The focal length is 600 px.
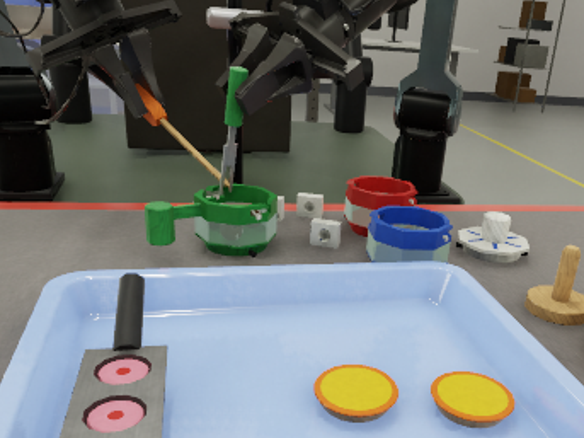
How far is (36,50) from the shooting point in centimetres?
63.8

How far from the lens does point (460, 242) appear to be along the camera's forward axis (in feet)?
2.09

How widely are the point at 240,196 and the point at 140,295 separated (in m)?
0.26

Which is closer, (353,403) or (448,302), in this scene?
(353,403)

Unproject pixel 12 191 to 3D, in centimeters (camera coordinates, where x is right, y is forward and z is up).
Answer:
(-36.5, 85.5, 3.1)

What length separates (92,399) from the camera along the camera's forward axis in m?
0.33

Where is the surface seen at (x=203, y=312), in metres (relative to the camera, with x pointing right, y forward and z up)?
(-0.070, 0.487, -0.076)

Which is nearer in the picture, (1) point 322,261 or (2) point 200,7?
(1) point 322,261

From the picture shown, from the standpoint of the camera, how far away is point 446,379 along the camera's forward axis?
38.4 centimetres

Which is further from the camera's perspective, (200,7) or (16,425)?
(200,7)

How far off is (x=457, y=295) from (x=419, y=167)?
0.47 metres

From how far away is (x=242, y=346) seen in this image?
440mm

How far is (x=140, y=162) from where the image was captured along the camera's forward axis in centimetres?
108.1

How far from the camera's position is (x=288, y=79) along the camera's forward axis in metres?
0.60

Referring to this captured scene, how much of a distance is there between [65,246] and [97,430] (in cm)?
34.1

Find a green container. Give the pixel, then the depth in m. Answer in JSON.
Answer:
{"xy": [229, 220], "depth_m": 0.587}

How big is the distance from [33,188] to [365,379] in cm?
63.2

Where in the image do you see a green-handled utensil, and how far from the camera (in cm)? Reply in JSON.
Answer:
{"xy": [240, 74], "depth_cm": 57.0}

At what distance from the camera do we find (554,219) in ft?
2.55
